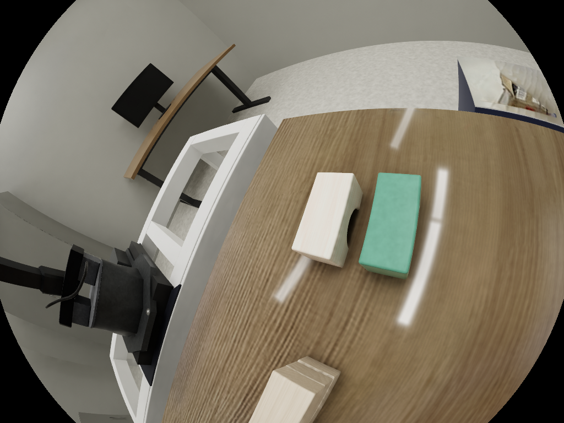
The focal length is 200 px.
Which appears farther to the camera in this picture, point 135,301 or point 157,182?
point 157,182

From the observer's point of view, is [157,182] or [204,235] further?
[157,182]

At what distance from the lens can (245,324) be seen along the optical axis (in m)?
0.157

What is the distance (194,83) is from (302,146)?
1.584 m

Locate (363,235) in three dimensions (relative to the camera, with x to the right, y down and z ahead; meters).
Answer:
(0.058, 0.017, 0.136)

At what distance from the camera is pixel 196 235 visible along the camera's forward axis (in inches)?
9.38

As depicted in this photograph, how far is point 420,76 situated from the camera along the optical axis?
100.6cm

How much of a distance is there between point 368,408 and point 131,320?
0.899 feet

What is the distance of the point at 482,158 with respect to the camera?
97 millimetres

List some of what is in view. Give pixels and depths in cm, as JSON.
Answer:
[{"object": "natural rectangle block", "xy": [282, 387], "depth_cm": 7.9}, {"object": "natural wooden arch block", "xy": [310, 239], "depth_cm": 12.6}, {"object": "green arch block", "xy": [396, 238], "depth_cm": 9.6}]

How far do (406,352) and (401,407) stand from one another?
0.131 feet

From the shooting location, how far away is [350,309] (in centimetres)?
11.9

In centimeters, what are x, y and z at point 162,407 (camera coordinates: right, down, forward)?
(-19.9, 32.8, 18.2)

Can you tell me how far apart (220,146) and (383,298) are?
368mm

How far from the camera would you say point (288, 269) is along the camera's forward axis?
159 millimetres

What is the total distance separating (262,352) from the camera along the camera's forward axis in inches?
5.40

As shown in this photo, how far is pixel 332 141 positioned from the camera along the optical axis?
0.189 metres

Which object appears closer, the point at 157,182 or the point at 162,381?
the point at 162,381
